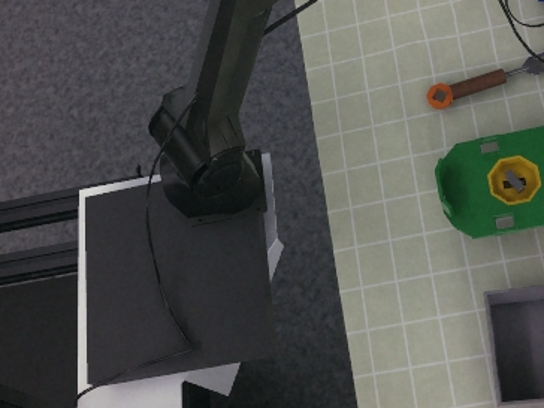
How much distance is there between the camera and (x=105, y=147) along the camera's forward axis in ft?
6.563

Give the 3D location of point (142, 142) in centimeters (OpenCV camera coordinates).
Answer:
(-29.5, -14.1, 197.4)

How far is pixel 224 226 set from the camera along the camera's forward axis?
0.979 m

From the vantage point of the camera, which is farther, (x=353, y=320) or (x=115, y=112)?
(x=115, y=112)

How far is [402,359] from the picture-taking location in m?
0.886

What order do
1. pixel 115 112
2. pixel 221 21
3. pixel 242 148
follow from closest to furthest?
pixel 221 21, pixel 242 148, pixel 115 112

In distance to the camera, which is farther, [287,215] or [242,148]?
[287,215]

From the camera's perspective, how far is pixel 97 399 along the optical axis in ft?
3.228

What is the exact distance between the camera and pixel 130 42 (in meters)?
2.081

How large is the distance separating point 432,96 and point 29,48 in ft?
4.797

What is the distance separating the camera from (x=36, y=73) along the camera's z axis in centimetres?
213.2

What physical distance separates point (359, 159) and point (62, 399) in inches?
17.87

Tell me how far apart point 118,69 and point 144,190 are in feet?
3.618

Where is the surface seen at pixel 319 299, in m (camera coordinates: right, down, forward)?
(0.096, 0.194, 1.724)

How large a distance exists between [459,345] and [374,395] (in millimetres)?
103

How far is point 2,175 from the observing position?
205.8 cm

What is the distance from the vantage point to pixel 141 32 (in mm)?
2082
